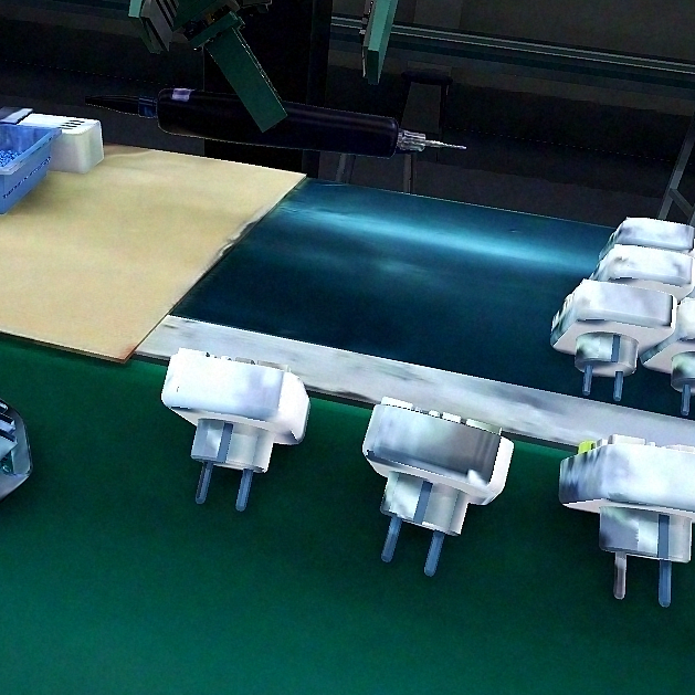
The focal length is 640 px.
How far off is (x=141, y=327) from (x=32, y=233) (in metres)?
0.182

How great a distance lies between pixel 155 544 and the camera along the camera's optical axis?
0.885ft

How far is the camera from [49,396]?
348mm

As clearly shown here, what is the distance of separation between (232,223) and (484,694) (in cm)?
45.2

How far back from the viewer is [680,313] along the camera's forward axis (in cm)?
37.7

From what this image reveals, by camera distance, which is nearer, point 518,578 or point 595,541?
point 518,578

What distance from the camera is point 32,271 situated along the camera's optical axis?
45.7 centimetres

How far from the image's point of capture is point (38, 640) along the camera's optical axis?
22.8 centimetres

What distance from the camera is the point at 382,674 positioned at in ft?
0.756

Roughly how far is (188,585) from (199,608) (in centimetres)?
1.2

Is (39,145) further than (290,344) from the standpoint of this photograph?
Yes

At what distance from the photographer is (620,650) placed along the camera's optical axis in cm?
24.9

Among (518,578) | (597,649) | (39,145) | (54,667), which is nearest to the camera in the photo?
(54,667)

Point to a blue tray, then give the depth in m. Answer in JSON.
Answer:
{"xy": [17, 136], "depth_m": 0.622}

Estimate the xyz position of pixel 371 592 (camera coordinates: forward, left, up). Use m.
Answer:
(0.260, -0.010, -0.100)

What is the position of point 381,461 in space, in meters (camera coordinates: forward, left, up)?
(0.252, -0.014, -0.045)

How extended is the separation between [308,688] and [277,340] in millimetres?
230

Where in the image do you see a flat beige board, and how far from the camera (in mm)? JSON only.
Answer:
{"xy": [143, 256], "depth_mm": 498}

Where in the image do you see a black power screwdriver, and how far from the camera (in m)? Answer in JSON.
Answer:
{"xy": [312, 124], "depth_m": 0.525}

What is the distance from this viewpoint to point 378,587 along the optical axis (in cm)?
26.3
